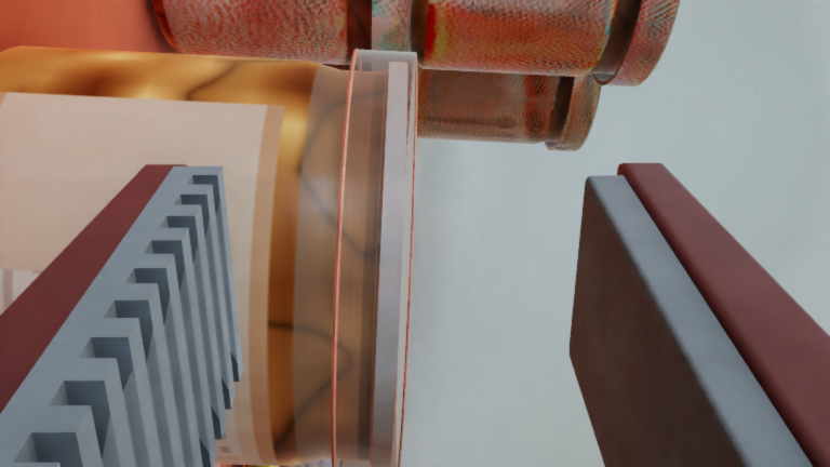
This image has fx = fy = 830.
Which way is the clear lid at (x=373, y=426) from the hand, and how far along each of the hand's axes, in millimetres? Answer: left 5, down 54, forward 46
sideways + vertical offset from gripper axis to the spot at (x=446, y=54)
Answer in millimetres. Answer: right 14, down 31
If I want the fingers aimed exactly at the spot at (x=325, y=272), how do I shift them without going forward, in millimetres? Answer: left 13, down 29
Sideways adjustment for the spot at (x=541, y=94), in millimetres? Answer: right 58
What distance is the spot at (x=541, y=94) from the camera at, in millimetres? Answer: 354
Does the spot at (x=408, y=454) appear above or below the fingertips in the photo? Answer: below
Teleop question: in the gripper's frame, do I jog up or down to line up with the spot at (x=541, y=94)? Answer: down
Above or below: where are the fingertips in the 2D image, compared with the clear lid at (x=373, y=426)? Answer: above
